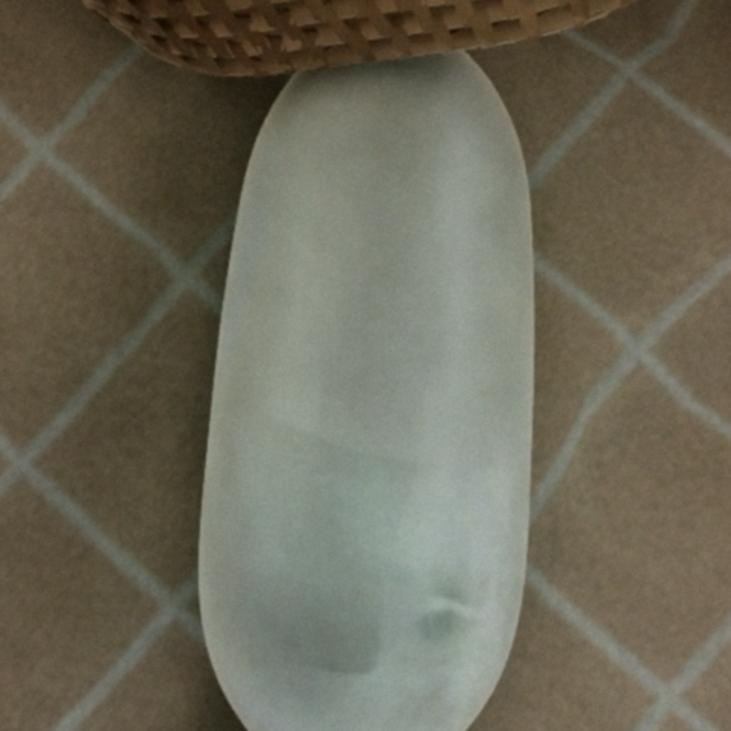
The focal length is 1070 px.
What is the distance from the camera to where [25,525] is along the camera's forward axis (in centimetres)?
20.3

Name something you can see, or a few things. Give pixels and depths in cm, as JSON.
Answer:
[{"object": "white vegetable", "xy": [404, 193], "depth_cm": 15.9}]

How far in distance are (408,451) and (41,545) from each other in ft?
0.286

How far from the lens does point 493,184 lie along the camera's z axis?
6.54 inches

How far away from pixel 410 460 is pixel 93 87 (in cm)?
11.7

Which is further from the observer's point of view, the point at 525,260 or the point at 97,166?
the point at 97,166

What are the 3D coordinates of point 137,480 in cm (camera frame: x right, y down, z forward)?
(-4.3, 2.2, 20.4)

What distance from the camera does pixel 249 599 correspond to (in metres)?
0.152

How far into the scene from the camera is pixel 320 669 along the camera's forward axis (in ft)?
0.483

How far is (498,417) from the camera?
0.159 m

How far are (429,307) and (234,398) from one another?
33 millimetres

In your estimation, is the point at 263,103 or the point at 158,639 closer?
the point at 158,639

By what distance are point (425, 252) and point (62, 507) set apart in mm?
91

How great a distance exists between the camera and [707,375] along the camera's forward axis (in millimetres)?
205

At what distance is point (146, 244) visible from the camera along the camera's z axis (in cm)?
21.3

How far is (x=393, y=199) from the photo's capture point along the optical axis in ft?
0.520

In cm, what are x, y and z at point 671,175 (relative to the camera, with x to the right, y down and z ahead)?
(6.1, -3.8, 21.3)

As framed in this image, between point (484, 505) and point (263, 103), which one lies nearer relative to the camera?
point (484, 505)
